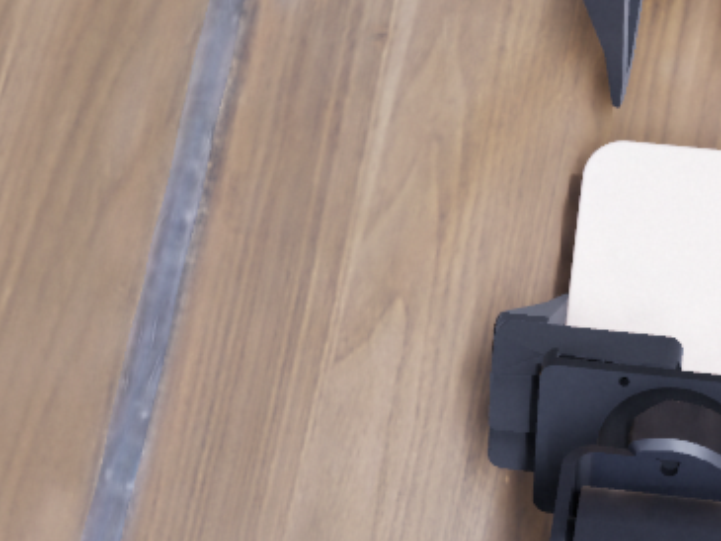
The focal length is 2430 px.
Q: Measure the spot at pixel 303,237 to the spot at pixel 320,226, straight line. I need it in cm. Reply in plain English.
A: Straight-line distance, the spot at pixel 303,237 to the spot at pixel 320,226: 1 cm.
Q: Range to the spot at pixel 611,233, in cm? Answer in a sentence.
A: Seen from the camera, the spot at pixel 611,233 lies at a depth of 98 cm.
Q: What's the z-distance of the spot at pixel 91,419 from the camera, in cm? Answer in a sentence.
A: The spot at pixel 91,419 sits 104 cm from the camera.
